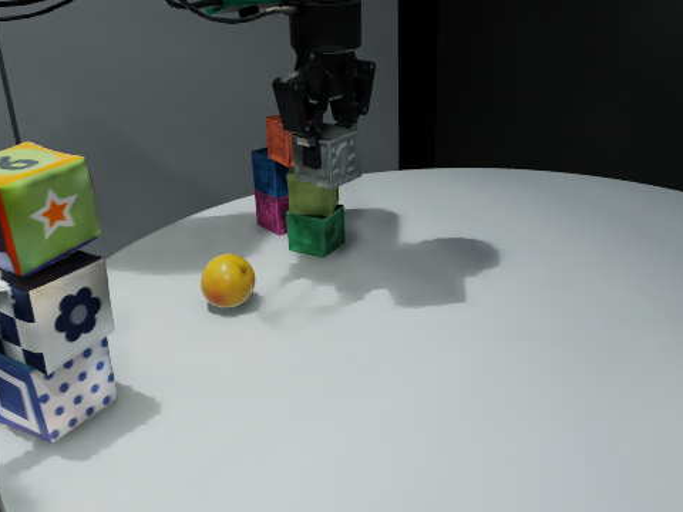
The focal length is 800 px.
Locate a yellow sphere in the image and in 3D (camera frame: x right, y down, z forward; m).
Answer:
[224, 282], at (-0.127, 0.028, 0.868)

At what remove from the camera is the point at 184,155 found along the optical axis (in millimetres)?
2039

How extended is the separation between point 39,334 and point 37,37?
4.509ft

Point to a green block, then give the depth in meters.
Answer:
(322, 235), 0.999 meters

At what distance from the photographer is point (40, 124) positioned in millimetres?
1883

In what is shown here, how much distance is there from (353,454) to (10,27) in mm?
1498

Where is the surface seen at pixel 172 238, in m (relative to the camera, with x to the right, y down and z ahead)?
(-0.227, -0.024, 1.085)

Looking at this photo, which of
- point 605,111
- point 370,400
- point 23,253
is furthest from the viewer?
point 605,111

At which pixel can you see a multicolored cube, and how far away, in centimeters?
(50, 192), 62.2 centimeters

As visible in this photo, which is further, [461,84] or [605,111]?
[461,84]

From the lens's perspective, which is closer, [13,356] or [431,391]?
[13,356]

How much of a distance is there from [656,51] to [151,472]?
1.180 meters

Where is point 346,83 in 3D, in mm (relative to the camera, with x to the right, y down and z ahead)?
(5, -184, 850)

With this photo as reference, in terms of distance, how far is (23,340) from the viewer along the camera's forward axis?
0.640 meters

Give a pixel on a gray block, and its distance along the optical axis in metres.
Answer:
(342,144), 0.862 metres

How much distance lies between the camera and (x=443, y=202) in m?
1.171

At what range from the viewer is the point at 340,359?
0.798 metres

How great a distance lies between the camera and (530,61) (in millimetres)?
1778

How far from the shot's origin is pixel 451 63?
6.890ft

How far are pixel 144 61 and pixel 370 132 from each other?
635 mm

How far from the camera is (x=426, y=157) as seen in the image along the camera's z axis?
2308mm
